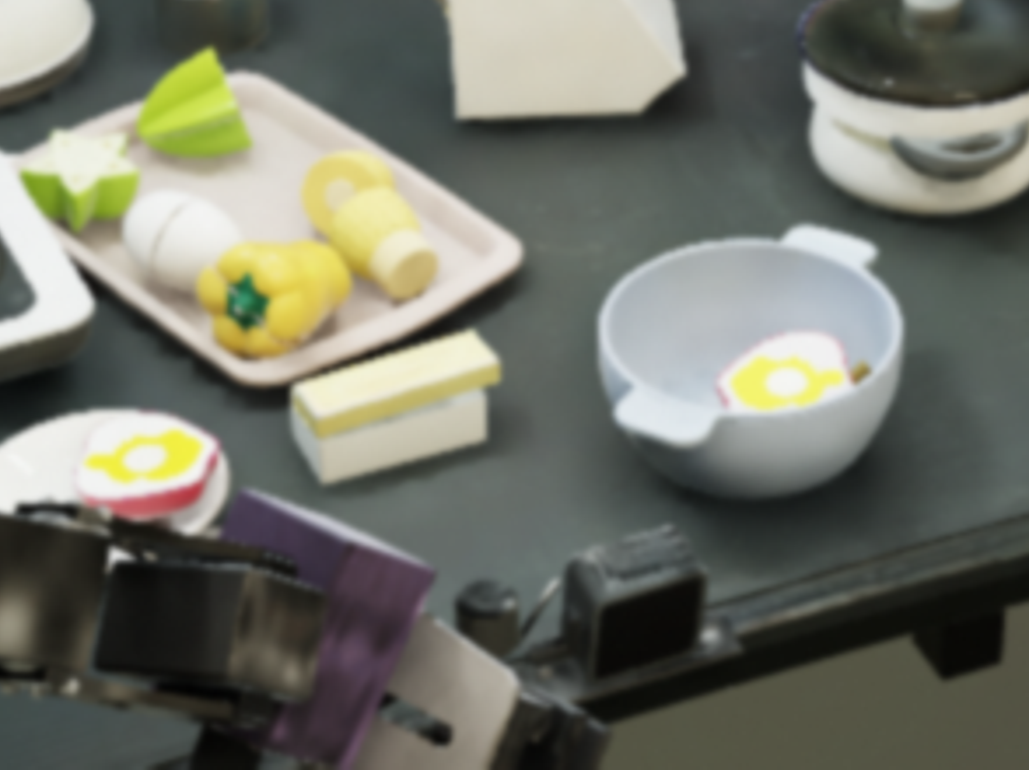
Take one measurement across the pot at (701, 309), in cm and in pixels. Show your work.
Real size ~ 11.7 cm
Opposite edges: (605, 392), (902, 343)
Size in the image = sqrt((902 - 605)**2 + (392 - 343)**2) = 301 px
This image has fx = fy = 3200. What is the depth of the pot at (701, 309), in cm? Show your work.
Depth = focal length * real size / size in the image = 3200 * 11.7 / 301 = 124.4 cm
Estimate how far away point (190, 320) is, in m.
1.344
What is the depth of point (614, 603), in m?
1.126
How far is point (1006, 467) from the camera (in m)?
1.270
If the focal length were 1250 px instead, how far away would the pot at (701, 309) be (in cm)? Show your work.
Depth = focal length * real size / size in the image = 1250 * 11.7 / 301 = 48.6 cm
